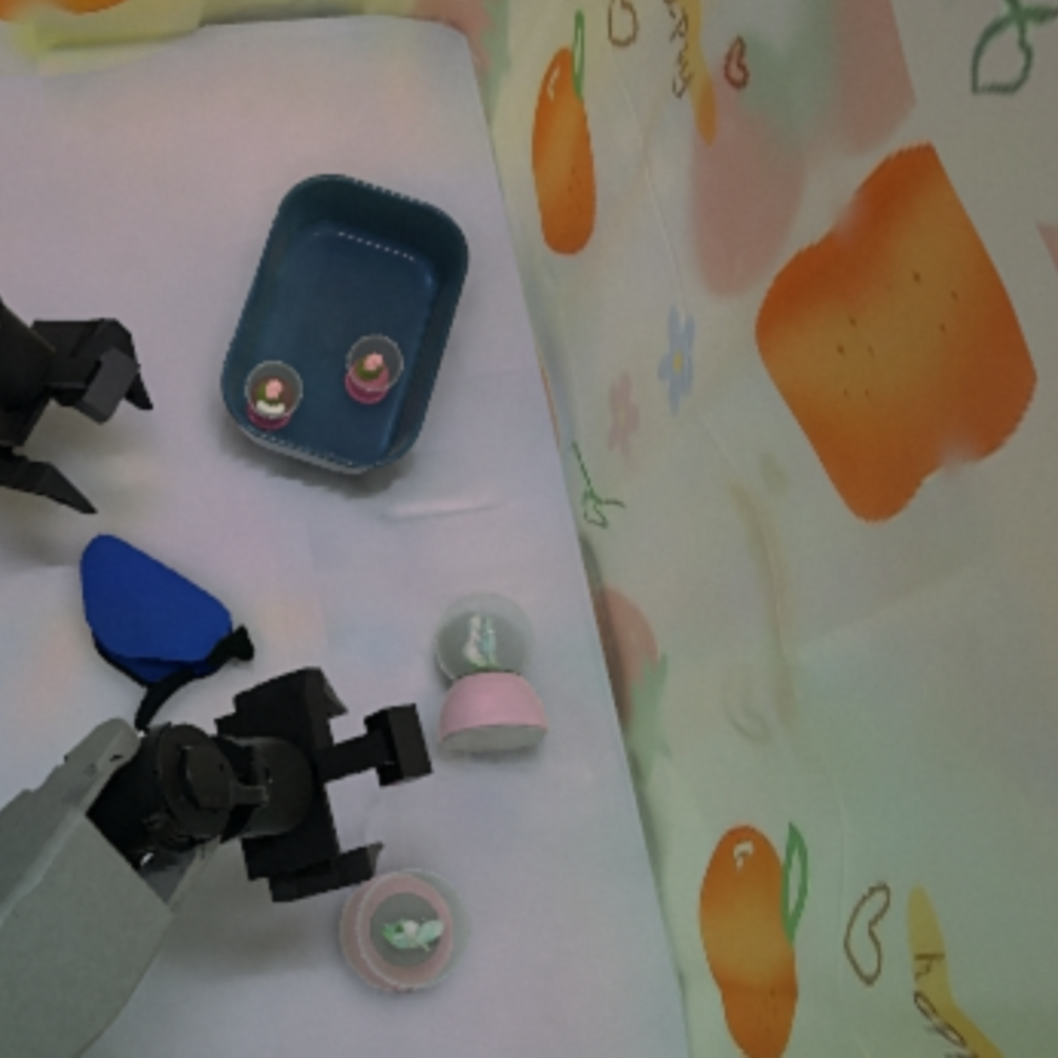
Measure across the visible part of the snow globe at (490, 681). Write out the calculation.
True size: about 12.0 cm
Edge pixels: (487, 590), (493, 748)
Size in the image = sqrt((493 - 487)^2 + (748 - 590)^2) = 158 px
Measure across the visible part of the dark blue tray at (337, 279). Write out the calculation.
True size: about 16.6 cm
Edge pixels: (248, 292), (443, 357)
Size in the image = sqrt((443 - 248)^2 + (357 - 292)^2) = 206 px
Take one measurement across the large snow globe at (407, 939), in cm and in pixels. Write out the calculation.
True size: about 7.7 cm
Edge pixels: (391, 874), (419, 987)
Size in the image = sqrt((419 - 391)^2 + (987 - 874)^2) = 116 px
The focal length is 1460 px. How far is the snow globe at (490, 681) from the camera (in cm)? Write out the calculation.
Depth = focal length * true size / size in the image = 1460 * 12.0 / 158 = 110.9 cm
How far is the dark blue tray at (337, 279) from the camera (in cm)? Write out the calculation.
Depth = focal length * true size / size in the image = 1460 * 16.6 / 206 = 117.7 cm
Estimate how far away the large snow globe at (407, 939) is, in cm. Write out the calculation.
Depth = focal length * true size / size in the image = 1460 * 7.7 / 116 = 96.9 cm
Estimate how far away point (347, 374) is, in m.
1.220
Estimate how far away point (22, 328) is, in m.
0.981
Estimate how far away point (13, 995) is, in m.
0.689
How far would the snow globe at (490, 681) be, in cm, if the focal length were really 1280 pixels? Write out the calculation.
Depth = focal length * true size / size in the image = 1280 * 12.0 / 158 = 97.2 cm
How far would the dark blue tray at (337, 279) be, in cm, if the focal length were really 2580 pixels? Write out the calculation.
Depth = focal length * true size / size in the image = 2580 * 16.6 / 206 = 207.9 cm
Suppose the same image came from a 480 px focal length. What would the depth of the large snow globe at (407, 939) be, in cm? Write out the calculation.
Depth = focal length * true size / size in the image = 480 * 7.7 / 116 = 31.9 cm
